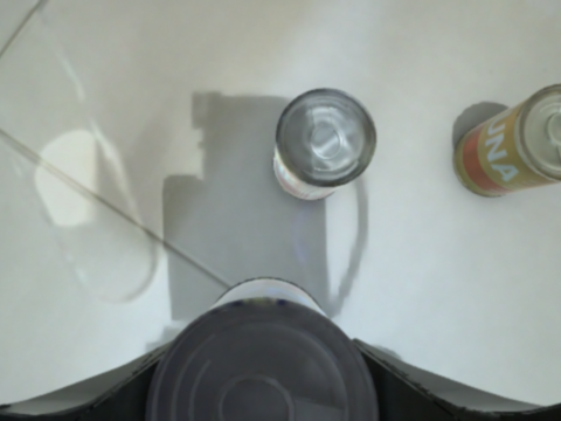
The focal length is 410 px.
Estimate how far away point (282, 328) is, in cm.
10.0
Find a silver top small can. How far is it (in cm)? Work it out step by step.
Pixel: (319, 153)
Endpoints: (292, 100), (347, 183)
Span in pixels = √((347 - 292)² + (183 - 100)²) = 100 px
Physical span ≈ 5.3 cm
Depth = focal length · physical span / span in pixels = 410 · 5.3 / 100 = 21.7 cm
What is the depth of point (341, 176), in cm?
22.0
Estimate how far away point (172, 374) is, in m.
0.099
